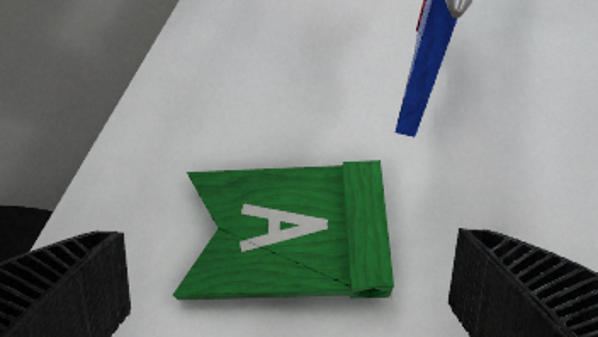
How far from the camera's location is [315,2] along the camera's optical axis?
26.8 centimetres

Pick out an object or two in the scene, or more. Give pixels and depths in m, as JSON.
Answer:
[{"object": "pennant", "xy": [328, 215], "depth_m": 0.190}]

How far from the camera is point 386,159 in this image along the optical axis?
0.715 ft

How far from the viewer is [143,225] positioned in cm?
20.1

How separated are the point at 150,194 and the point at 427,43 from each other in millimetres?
133

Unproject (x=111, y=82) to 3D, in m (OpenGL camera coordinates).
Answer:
(-0.475, 0.216, -1.194)

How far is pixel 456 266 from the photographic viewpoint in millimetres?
134

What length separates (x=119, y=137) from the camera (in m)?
0.223

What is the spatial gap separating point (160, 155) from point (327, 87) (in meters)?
0.088

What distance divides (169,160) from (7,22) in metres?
1.360

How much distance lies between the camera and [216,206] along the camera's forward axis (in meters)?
0.195

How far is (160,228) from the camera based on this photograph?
0.200 metres

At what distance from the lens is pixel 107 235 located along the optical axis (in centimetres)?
13.3

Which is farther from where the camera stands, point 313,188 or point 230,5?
point 230,5

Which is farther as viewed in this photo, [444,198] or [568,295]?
[444,198]

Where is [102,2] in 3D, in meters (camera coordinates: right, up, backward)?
(-0.551, 0.464, -1.333)

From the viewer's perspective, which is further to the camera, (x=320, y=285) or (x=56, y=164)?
(x=56, y=164)

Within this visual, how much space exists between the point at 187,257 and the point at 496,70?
0.180 m
